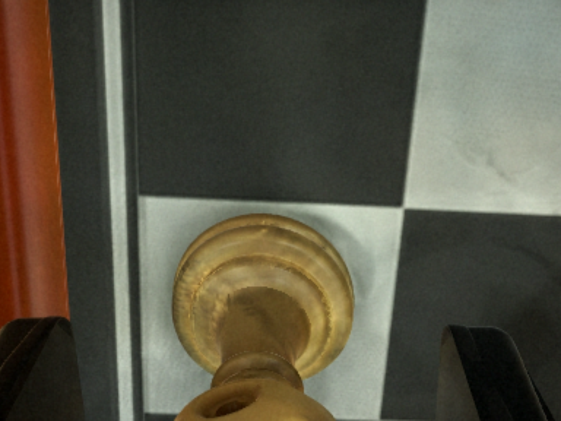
[request] At what distance from the camera does the light wooden chess pawn at (262, 342) appear?
[reply] About 97mm
[request] Work out how far the light wooden chess pawn at (262, 342) is from the spot at (54, 73).
[reply] About 48mm
[request] Looking at this photo, what's the depth of the spot at (43, 82)?
[reply] About 107mm
[request] camera to the spot at (54, 73) distance pls
[reply] About 107mm
[request] Do you think the spot at (335, 355) or the spot at (9, 382) is closer to the camera?
[reply] The spot at (9, 382)
[request] Along the optical axis, what's the offset from the spot at (48, 396) to the spot at (234, 158)?
[reply] About 39mm
[request] Next, the distance between the spot at (284, 46) and the spot at (48, 396).
[reply] About 57mm
